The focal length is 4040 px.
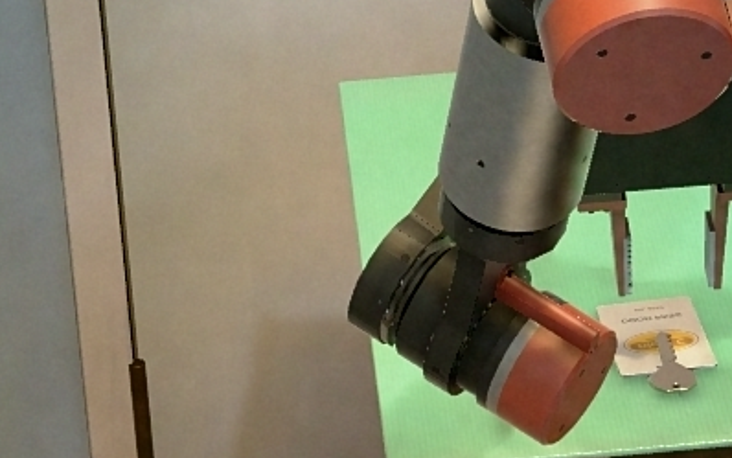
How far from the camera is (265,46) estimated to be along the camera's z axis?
9.062ft

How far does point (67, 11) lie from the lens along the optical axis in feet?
8.927

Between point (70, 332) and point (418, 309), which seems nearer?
point (418, 309)

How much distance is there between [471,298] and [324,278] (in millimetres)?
1011

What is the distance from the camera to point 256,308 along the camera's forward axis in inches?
112.38

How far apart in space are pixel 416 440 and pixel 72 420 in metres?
0.755

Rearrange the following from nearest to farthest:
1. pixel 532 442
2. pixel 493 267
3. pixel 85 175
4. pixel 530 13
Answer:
pixel 530 13 < pixel 493 267 < pixel 532 442 < pixel 85 175

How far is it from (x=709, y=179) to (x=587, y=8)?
57.7 centimetres

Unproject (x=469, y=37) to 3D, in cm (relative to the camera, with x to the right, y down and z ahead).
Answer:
(4.4, -8.2, 172.9)

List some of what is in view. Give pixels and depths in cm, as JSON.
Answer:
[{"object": "door pass card", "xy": [670, 330], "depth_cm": 224.9}]

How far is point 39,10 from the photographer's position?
8.958 ft

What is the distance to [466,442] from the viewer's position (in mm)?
2158

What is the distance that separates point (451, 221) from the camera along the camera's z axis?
71.30 inches

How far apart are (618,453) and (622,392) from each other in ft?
0.205

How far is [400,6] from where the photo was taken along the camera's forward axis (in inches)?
108.80

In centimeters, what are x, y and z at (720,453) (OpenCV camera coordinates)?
(19.6, 12.4, 223.6)

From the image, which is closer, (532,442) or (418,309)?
(418,309)

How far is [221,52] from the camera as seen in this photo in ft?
9.052
